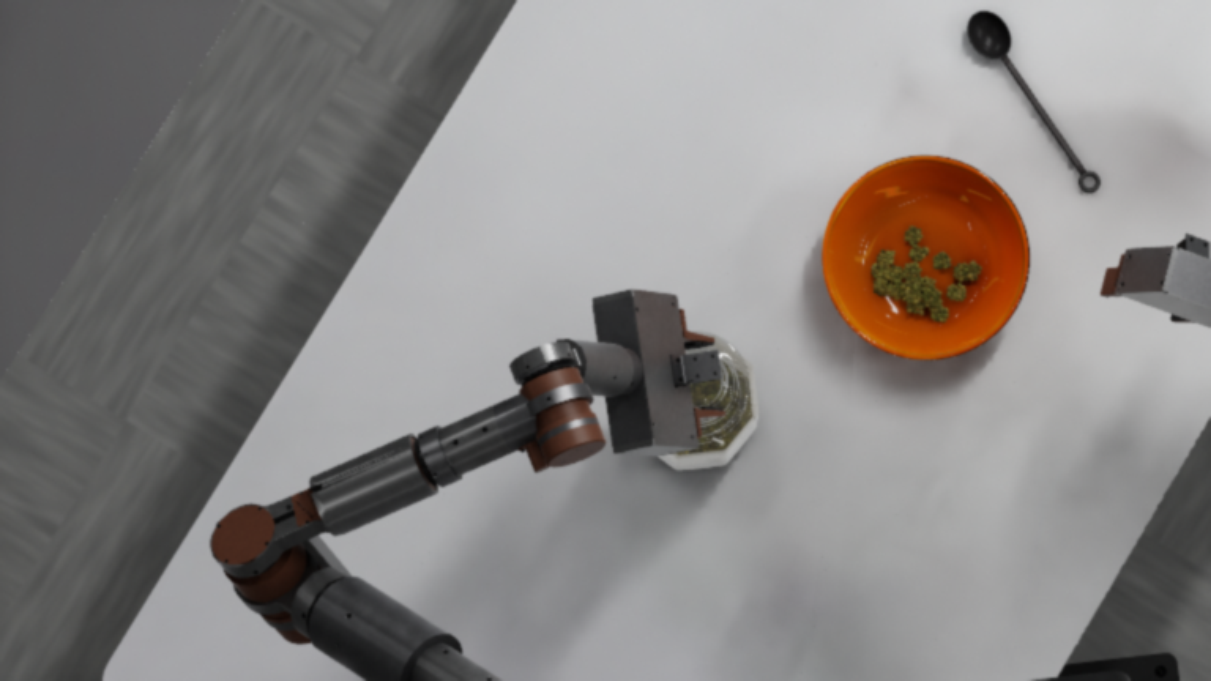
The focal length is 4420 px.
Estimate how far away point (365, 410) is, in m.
4.343
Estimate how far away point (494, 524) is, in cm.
432.5
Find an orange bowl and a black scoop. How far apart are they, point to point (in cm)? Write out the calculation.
Orange bowl: pixel (997, 241), depth: about 433.0 cm
Black scoop: pixel (991, 38), depth: about 438.8 cm
Difference in the image plane: about 20.3 cm
Depth difference = 438.8 - 433.0 = 5.8 cm
Total distance = sqrt(difference in the image plane^2 + depth difference^2) = sqrt(20.3^2 + 5.8^2) = 21.1 cm
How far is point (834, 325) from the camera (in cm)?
435.0
